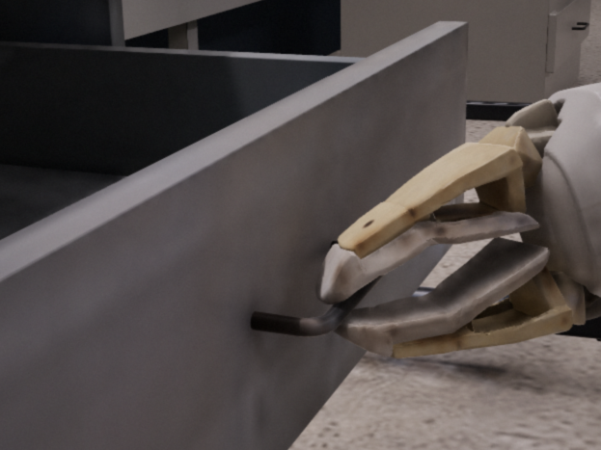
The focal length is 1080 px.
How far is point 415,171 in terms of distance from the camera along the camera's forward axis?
1.993 ft

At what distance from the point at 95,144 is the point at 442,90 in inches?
10.21

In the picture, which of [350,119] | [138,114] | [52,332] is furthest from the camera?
[138,114]

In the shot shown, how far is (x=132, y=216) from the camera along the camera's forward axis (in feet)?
1.047

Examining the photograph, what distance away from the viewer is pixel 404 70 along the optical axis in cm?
56.8

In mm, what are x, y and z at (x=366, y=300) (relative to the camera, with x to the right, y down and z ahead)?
(33, 38, 545)

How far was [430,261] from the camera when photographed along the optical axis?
26.05 inches

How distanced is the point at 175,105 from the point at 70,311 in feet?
1.476

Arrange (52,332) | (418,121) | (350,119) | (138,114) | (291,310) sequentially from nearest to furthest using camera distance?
1. (52,332)
2. (291,310)
3. (350,119)
4. (418,121)
5. (138,114)

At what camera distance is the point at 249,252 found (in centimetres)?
40.2

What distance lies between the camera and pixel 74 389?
299mm

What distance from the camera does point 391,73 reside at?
546 millimetres

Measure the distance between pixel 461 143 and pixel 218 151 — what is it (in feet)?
1.159

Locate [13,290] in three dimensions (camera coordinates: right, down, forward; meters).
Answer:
(-0.071, 0.016, 0.268)

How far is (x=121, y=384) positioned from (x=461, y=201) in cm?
43.6

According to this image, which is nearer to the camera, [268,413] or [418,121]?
[268,413]

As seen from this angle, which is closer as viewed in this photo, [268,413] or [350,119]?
[268,413]

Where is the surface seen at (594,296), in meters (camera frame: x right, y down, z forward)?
(0.119, 0.029, 0.439)

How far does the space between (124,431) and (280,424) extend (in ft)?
0.433

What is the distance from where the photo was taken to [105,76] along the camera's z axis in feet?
2.440

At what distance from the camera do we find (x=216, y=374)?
15.20 inches

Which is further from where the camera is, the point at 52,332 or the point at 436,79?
the point at 436,79

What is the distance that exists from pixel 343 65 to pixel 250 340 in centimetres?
30.5
